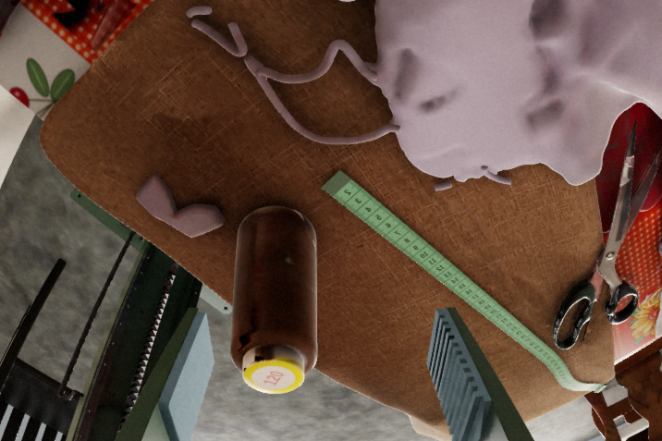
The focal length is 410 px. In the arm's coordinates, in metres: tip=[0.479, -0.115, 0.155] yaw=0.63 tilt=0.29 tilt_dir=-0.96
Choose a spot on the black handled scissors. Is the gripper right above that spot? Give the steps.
Black handled scissors: pixel (628, 216)
Spot straight below the gripper: (320, 149)
Error right in the image ≈ 0.242 m
Error up in the image ≈ -0.033 m
Image right, in the arm's axes = (cos(yaw), sin(yaw)) = (cos(0.63), sin(0.63)) = (0.808, 0.589)
Image up, in the arm's axes = (-sin(yaw), cos(yaw)) = (-0.589, 0.808)
Move = error right · image right + error up · image up = 0.242 · (0.808, 0.589) + (-0.033) · (-0.589, 0.808) = (0.215, 0.116) m
Goal = tip + move = (0.479, -0.115) + (0.215, 0.116) = (0.694, 0.001) m
Distance to move = √(0.215² + 0.116²) = 0.244 m
Lined up (within 0.02 m)? 0.244 ≥ 0.02, so no
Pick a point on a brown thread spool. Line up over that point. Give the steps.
Brown thread spool: pixel (271, 246)
Spot straight below the gripper: (320, 149)
Error right in the image ≈ -0.029 m
Error up in the image ≈ -0.040 m
Image right, in the arm's axes = (cos(yaw), sin(yaw)) = (cos(0.63), sin(0.63)) = (0.808, 0.589)
Image up, in the arm's axes = (-sin(yaw), cos(yaw)) = (-0.589, 0.808)
Move = error right · image right + error up · image up = -0.029 · (0.808, 0.589) + (-0.040) · (-0.589, 0.808) = (0.000, -0.049) m
Goal = tip + move = (0.479, -0.115) + (0.000, -0.049) = (0.479, -0.164) m
Distance to move = √(0.000² + (-0.049)²) = 0.049 m
Lined up before the move (within 0.02 m)? 0.049 ≥ 0.02, so no
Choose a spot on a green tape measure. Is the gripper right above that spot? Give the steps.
Green tape measure: pixel (425, 253)
Spot straight below the gripper: (320, 149)
Error right in the image ≈ 0.079 m
Error up in the image ≈ -0.082 m
Image right, in the arm's axes = (cos(yaw), sin(yaw)) = (cos(0.63), sin(0.63)) = (0.808, 0.589)
Image up, in the arm's axes = (-sin(yaw), cos(yaw)) = (-0.589, 0.808)
Move = error right · image right + error up · image up = 0.079 · (0.808, 0.589) + (-0.082) · (-0.589, 0.808) = (0.112, -0.020) m
Goal = tip + move = (0.479, -0.115) + (0.112, -0.020) = (0.591, -0.135) m
Distance to move = √(0.112² + (-0.020)²) = 0.114 m
Lined up (within 0.02 m)? 0.114 ≥ 0.02, so no
